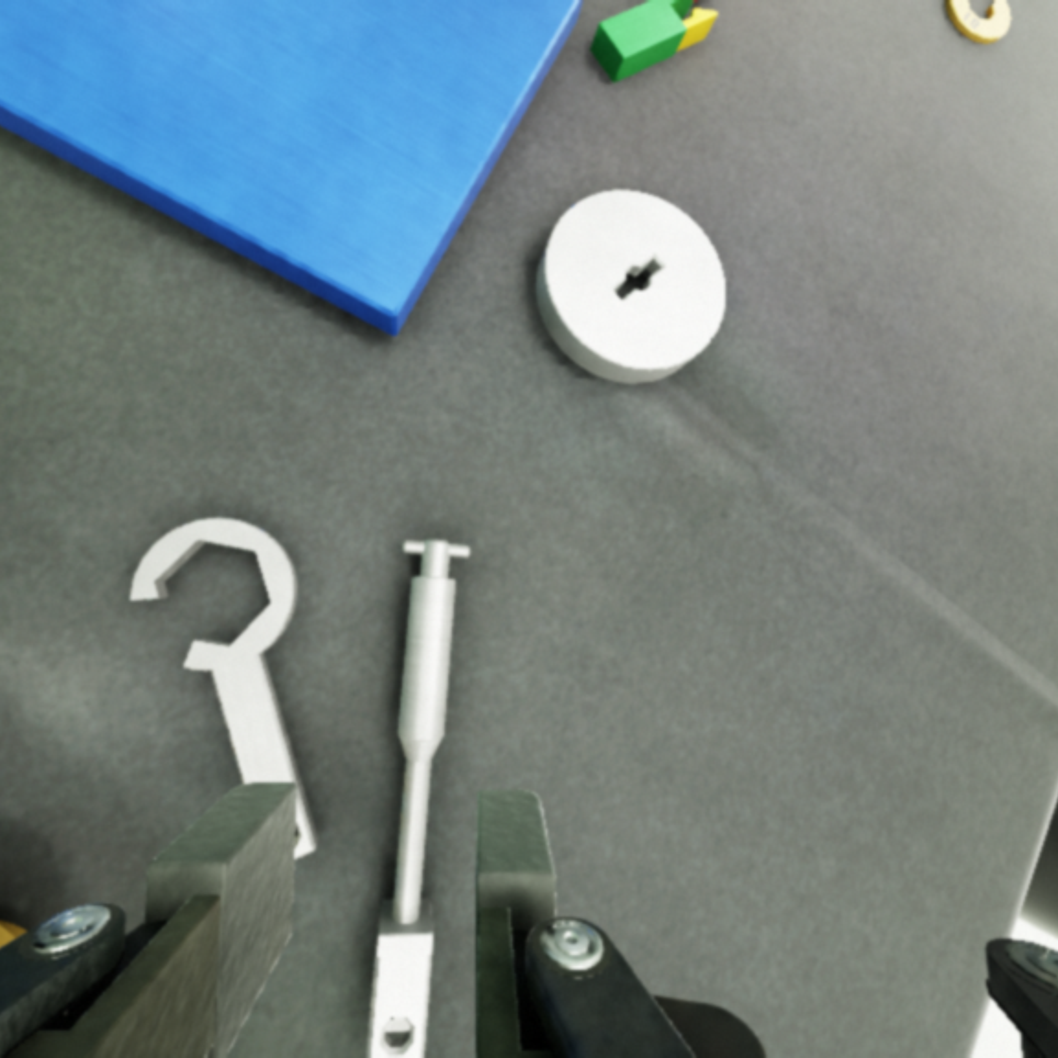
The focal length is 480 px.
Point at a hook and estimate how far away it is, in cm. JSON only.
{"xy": [243, 719], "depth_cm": 11.1}
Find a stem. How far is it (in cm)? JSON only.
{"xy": [388, 994], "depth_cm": 10.1}
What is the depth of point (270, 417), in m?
0.13
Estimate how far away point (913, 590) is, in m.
0.15
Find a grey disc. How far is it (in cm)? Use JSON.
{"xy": [662, 316], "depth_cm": 13.8}
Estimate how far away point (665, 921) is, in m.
0.13
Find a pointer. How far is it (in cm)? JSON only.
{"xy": [623, 46], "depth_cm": 15.2}
